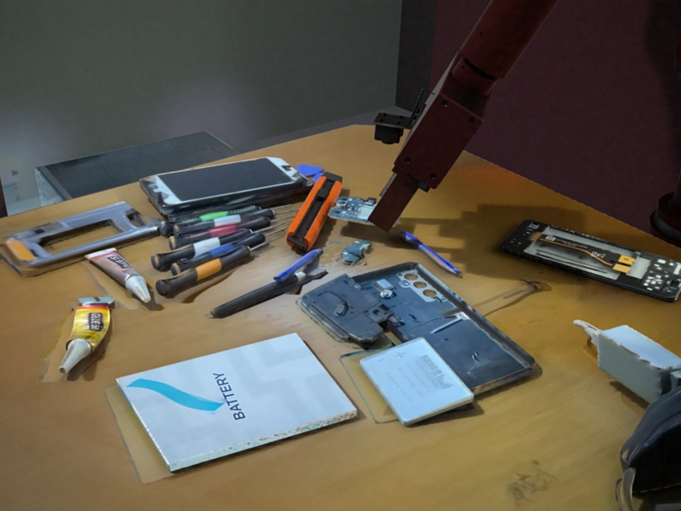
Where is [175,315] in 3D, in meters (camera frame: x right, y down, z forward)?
(-0.135, 0.049, 0.646)

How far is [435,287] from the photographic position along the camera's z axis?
692mm

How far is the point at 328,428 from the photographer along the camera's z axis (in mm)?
533

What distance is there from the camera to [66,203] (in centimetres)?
81.8

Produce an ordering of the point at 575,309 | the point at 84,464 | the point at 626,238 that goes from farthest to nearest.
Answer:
the point at 626,238, the point at 575,309, the point at 84,464

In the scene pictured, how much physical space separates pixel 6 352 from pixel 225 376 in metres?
0.172

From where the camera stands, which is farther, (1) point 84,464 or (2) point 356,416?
(2) point 356,416

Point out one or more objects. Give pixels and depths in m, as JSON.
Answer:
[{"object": "white charger plug", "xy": [632, 351], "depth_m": 0.536}, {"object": "phone main circuit board", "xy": [364, 208], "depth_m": 0.779}, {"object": "phone battery", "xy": [411, 376], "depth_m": 0.569}, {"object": "white-edged phone screen", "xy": [257, 179], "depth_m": 0.832}, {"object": "white flat box", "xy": [247, 412], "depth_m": 0.534}]

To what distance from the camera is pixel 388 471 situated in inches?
19.69

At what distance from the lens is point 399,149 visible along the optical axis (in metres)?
0.979

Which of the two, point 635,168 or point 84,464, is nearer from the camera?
point 84,464

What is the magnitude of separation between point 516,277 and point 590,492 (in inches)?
10.22

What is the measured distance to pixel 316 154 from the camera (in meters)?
0.956

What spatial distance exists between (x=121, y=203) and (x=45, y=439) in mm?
340

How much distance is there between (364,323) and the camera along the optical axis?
0.625m

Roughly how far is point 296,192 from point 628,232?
344 mm

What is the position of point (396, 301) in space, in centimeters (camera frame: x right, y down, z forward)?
(4.7, 3.9, 67.1)

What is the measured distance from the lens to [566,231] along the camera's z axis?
78.8 cm
